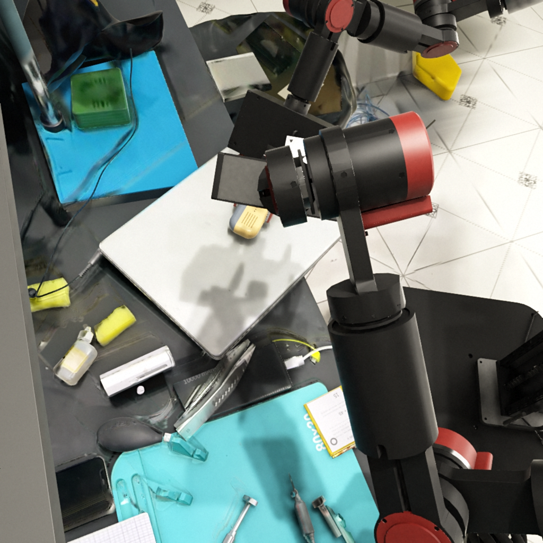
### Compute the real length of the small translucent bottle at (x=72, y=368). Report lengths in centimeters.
~6.7cm

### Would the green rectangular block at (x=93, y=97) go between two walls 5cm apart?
no

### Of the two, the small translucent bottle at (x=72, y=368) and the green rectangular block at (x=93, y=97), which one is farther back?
the green rectangular block

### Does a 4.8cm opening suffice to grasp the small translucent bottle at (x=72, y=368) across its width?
yes

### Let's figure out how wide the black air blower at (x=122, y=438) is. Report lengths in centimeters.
~4.2cm

